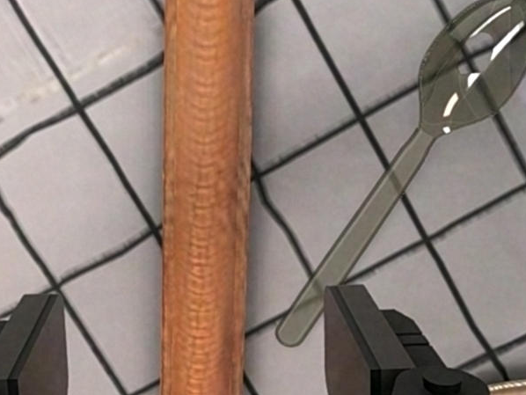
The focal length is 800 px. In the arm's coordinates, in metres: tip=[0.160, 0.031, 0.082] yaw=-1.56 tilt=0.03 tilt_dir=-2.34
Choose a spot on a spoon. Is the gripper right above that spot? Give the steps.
Spoon: pixel (510, 57)
Spot straight below the gripper: (187, 209)
Error right in the image: about 0.101 m
Error up in the image: about 0.040 m
Image right, in the arm's axes = (cos(yaw), sin(yaw)) = (cos(-1.56), sin(-1.56)) = (0.011, -1.000)
Image up, in the arm's axes = (-sin(yaw), cos(yaw)) = (1.000, 0.011)
Move = error right * image right + error up * image up = 0.101 * (0.011, -1.000) + 0.040 * (1.000, 0.011) = (0.041, -0.101) m
New position = tip + move = (0.160, 0.031) + (0.041, -0.101) = (0.201, -0.070) m
Length of the move = sqrt(0.041^2 + (-0.101)^2) = 0.109 m
Lined up (within 0.02 m)? 0.109 >= 0.02, so no
